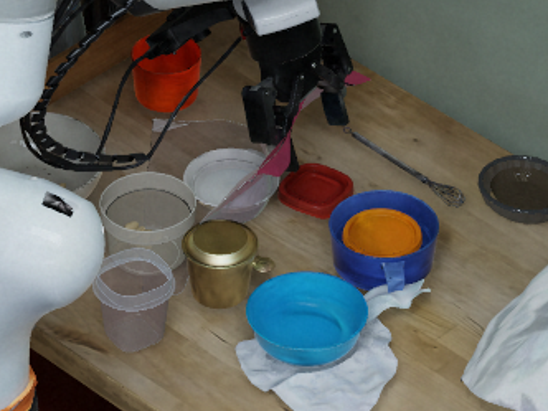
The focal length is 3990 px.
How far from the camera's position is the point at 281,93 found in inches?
153.29

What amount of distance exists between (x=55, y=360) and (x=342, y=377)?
28.2 cm

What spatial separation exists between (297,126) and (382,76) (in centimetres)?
12.3

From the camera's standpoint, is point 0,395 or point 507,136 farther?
point 507,136

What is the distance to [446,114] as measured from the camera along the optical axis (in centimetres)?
412.3

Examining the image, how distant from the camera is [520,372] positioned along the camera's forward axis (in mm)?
3689

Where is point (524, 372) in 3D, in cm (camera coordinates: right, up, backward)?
(23.2, -15.4, -368.8)

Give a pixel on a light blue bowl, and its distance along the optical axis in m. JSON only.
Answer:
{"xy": [289, 324], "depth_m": 3.830}

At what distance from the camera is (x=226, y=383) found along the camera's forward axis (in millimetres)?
3771

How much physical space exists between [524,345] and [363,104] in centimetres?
49.3

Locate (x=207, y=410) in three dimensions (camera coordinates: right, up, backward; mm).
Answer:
(-63, -192, -3742)

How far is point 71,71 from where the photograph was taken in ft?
13.483

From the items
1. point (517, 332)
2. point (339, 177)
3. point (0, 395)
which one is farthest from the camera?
point (339, 177)

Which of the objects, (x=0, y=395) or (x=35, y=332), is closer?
(x=0, y=395)

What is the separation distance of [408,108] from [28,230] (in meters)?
0.847

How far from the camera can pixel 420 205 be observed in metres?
3.912

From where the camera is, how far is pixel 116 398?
3.784m

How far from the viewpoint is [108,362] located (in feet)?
12.448
